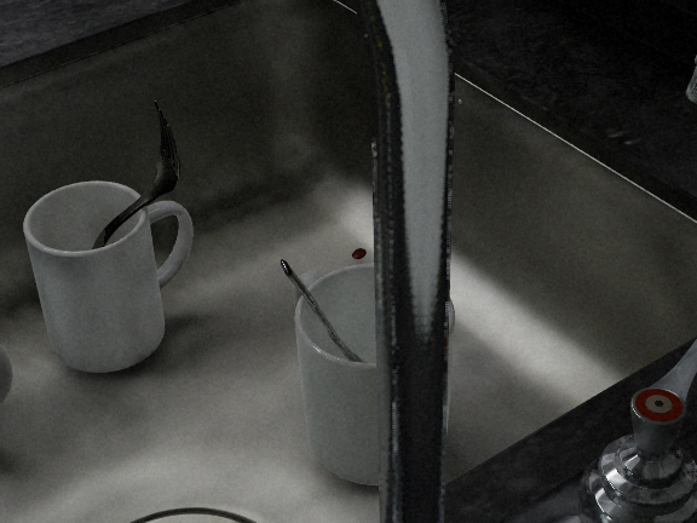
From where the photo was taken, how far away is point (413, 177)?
11.15 inches

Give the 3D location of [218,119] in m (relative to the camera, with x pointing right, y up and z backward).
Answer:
(-0.084, 0.092, -0.846)

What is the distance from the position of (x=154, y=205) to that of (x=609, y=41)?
27.1cm

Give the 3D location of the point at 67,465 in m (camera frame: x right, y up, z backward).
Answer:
(-0.150, -0.108, -0.695)

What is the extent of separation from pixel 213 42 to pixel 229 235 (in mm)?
123

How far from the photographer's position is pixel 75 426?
717 millimetres

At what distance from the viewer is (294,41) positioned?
84.0 centimetres

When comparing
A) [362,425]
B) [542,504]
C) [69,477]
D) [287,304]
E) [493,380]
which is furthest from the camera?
[287,304]

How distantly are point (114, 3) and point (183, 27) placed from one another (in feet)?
0.145

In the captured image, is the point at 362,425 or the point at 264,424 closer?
the point at 362,425

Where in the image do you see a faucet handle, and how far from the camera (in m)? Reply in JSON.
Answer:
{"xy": [650, 431], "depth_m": 0.420}

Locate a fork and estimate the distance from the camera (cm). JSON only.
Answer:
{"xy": [170, 151], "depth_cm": 69.9}

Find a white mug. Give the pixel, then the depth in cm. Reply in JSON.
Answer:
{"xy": [104, 294], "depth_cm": 70.9}

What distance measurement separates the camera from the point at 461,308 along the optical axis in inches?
30.71

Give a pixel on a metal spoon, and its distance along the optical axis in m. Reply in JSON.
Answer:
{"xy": [304, 288], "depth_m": 0.561}

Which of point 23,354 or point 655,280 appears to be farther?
point 23,354

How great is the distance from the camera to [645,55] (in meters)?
0.724

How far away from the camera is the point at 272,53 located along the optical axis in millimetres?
844

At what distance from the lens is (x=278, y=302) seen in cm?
79.4

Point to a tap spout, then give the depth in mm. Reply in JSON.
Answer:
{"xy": [405, 51], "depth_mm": 265}

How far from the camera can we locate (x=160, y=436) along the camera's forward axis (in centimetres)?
71.0

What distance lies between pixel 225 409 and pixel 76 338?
0.092 metres
